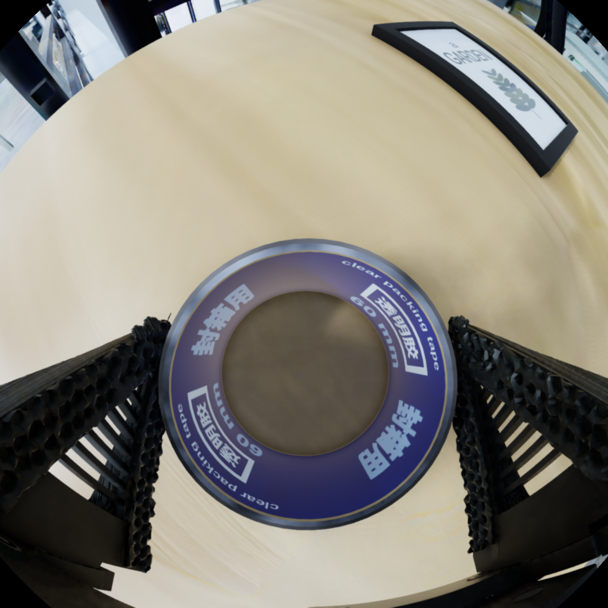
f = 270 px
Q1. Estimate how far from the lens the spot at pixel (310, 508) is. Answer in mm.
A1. Approximately 67 mm.

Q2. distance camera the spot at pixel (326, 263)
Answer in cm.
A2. Its depth is about 8.2 cm.

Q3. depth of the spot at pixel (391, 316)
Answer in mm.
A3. Looks like 95 mm.

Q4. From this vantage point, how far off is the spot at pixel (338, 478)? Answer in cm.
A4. 8.5 cm.

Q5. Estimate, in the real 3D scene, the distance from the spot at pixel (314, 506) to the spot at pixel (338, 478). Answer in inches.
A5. Roughly 0.8 in.

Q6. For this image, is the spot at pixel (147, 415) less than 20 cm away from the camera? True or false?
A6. true

